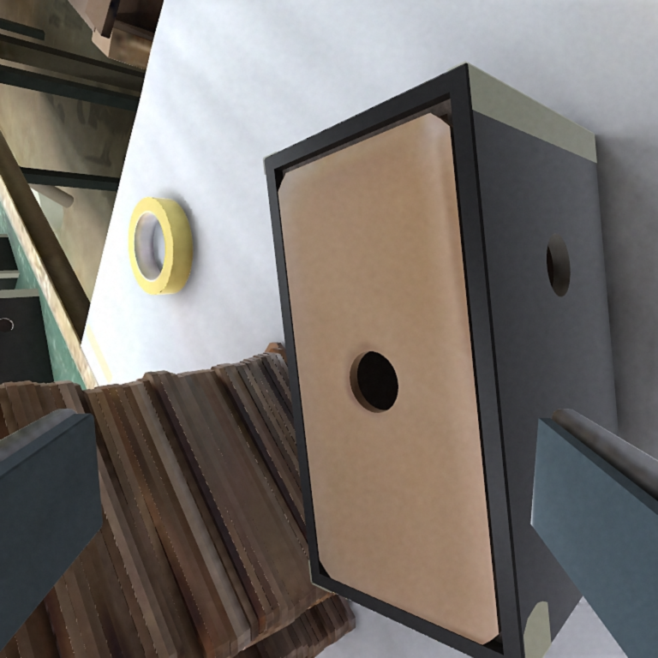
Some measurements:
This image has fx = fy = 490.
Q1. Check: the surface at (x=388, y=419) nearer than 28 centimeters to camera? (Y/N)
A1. Y

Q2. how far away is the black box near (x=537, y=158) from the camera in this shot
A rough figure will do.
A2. 20 centimeters

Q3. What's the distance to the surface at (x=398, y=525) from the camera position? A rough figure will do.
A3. 20 centimeters

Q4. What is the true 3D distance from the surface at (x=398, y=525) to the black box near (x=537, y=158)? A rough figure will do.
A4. 16 centimeters

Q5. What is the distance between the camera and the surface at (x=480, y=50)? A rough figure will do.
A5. 29 centimeters

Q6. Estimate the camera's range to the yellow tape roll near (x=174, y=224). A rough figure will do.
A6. 52 centimeters

